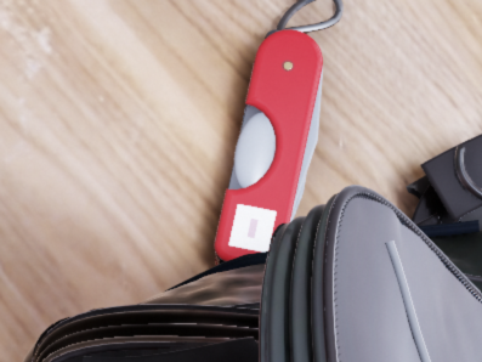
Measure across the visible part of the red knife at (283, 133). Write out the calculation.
Actual size ≈ 3.5 cm
Edges: (241, 124), (316, 141)
Apparent size = √((316 - 241)² + (141 - 124)²) = 77 px
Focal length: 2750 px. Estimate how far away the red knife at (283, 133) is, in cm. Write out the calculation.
Depth = focal length × actual size / apparent size = 2750 × 3.5 / 77 = 125.0 cm
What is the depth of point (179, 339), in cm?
104.5
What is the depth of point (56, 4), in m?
1.272
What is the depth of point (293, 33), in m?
1.249
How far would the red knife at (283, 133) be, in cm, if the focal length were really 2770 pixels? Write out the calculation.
Depth = focal length × actual size / apparent size = 2770 × 3.5 / 77 = 125.9 cm
